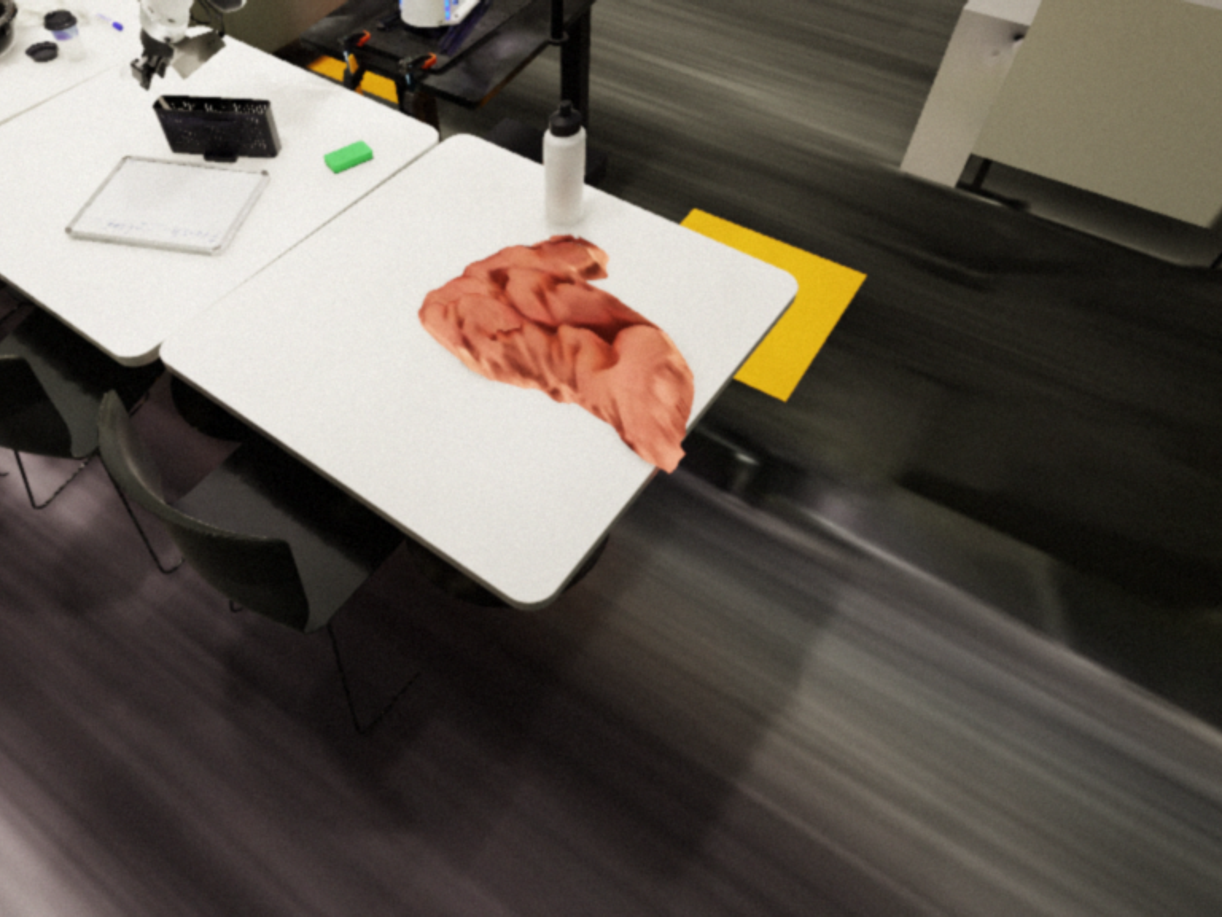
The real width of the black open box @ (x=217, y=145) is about 0.14 m.
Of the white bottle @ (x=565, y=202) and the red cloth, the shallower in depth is the red cloth.
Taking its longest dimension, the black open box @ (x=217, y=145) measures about 0.26 m.
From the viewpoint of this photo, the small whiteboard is 1.74 m away.
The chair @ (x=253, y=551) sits 1.28 m from the camera.
